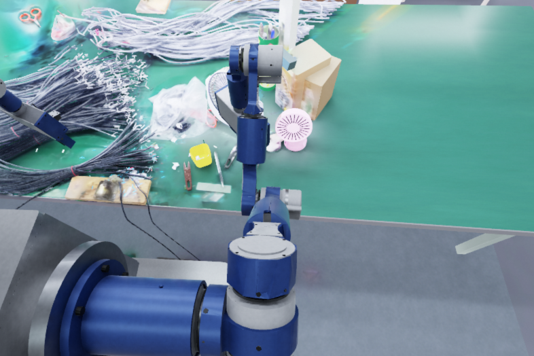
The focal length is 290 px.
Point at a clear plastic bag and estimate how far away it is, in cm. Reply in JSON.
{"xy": [183, 100], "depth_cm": 98.7}
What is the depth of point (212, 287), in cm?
32.4
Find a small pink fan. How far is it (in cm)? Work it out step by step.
Position in the image: (299, 122)
Edges: (276, 121), (308, 135)
Size in pixels = sqrt((308 - 276)**2 + (135 - 121)**2) = 35 px
Real size ~ 10.9 cm
Depth = focal length * real size / size in pixels = 290 * 10.9 / 35 = 90.3 cm
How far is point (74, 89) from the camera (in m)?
0.949
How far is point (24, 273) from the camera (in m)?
0.284
